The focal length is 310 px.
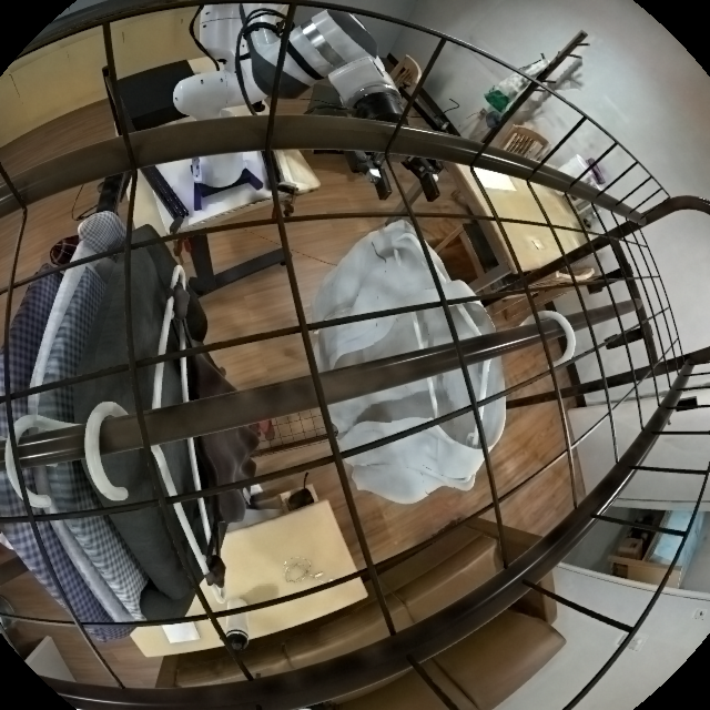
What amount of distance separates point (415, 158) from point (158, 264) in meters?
0.370

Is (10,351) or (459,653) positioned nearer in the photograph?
(10,351)

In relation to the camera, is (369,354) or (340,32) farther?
(369,354)

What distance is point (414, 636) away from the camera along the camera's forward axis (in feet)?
0.254

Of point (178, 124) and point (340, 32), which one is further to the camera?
point (340, 32)

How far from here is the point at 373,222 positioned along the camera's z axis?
1.959 metres

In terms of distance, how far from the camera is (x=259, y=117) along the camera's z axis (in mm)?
95

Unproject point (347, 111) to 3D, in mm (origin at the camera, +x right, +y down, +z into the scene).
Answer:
(-10, -340, 341)

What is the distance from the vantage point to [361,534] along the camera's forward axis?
3.43 inches

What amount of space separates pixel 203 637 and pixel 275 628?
30.8cm

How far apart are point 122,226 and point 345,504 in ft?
5.178

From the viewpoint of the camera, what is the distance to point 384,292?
1.484 feet

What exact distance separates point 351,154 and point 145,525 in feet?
1.494

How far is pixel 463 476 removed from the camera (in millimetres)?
374

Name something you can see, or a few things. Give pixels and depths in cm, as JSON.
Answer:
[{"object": "clothes rack", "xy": [108, 161], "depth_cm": 7.6}]

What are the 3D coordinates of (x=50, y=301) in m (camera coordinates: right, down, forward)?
(-0.337, -0.060, 0.222)

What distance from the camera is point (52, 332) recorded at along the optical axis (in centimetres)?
18.5

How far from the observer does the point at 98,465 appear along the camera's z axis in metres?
0.097
